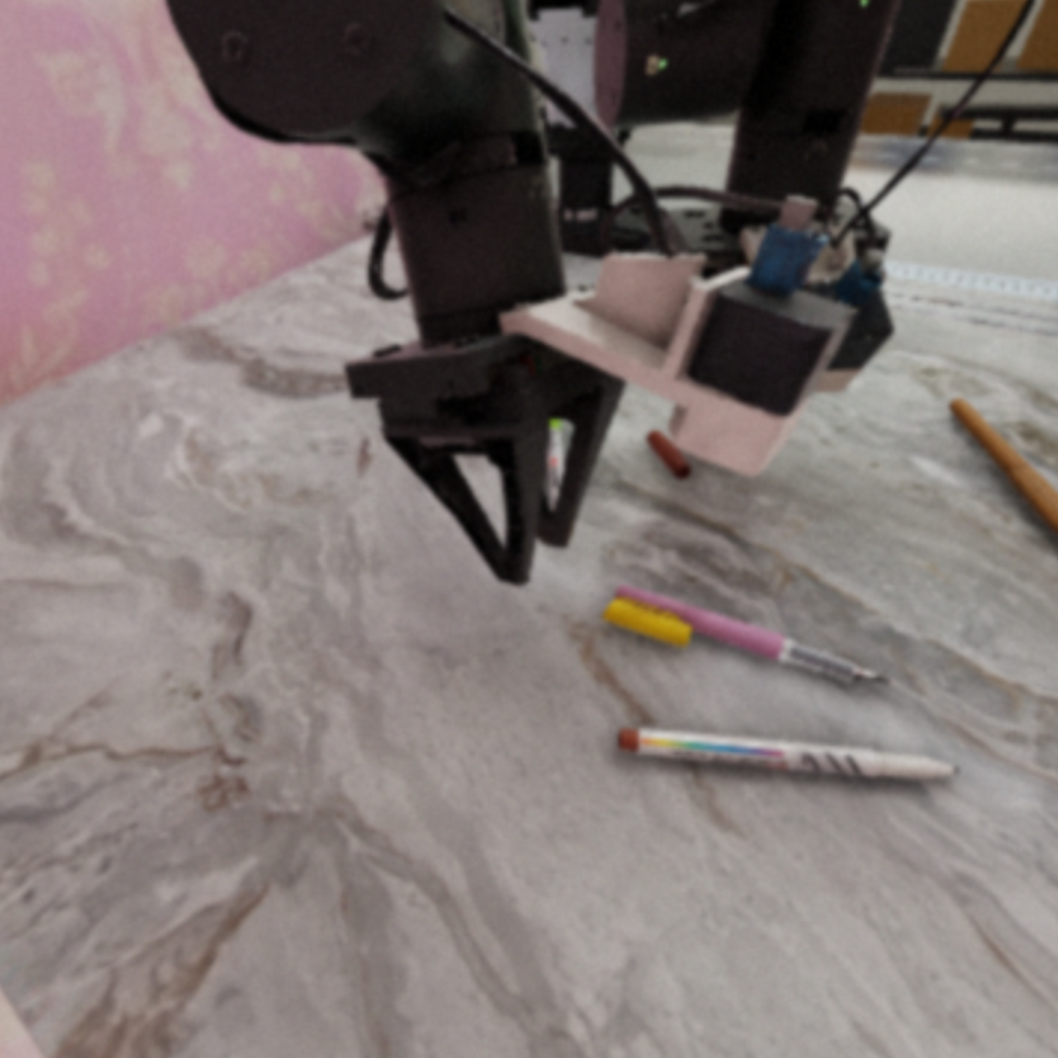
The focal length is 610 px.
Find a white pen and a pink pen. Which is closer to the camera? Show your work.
White pen: at (830, 756), depth ~ 24.2 cm
Pink pen: at (726, 628), depth ~ 28.9 cm
Compare the depths: 24.2 < 28.9
Answer: white pen
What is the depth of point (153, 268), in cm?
64.0
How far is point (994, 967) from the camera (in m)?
0.20
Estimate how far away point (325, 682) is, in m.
0.29
